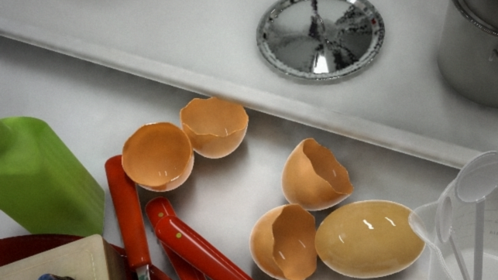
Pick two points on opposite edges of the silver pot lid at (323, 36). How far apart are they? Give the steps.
Physical size ≈ 9.9 cm
Opposite edges: (256, 36), (384, 36)
Size in the image = 384 - 256 = 128 px
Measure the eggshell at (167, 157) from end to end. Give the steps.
Physical size ≈ 4.6 cm
Opposite edges: (121, 157), (193, 157)
Size in the image = 193 - 121 = 72 px
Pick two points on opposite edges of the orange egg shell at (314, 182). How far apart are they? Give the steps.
Physical size ≈ 4.0 cm
Opposite edges: (291, 154), (333, 205)
Size in the image = √((333 - 291)² + (205 - 154)²) = 66 px
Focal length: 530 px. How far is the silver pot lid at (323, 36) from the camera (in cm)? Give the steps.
Depth = focal length · physical size / size in the image = 530 · 9.9 / 128 = 41.0 cm
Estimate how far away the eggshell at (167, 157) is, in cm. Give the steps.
Depth = focal length · physical size / size in the image = 530 · 4.6 / 72 = 33.9 cm
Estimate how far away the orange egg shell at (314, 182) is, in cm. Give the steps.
Depth = focal length · physical size / size in the image = 530 · 4.0 / 66 = 32.1 cm
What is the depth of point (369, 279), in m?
0.317
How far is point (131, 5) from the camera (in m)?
0.449
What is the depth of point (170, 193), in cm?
35.7
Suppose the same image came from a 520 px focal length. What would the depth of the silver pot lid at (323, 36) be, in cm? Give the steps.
Depth = focal length · physical size / size in the image = 520 · 9.9 / 128 = 40.2 cm
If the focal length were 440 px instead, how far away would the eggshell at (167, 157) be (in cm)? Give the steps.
Depth = focal length · physical size / size in the image = 440 · 4.6 / 72 = 28.1 cm
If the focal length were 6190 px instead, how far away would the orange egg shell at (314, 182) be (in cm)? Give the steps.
Depth = focal length · physical size / size in the image = 6190 · 4.0 / 66 = 375.2 cm
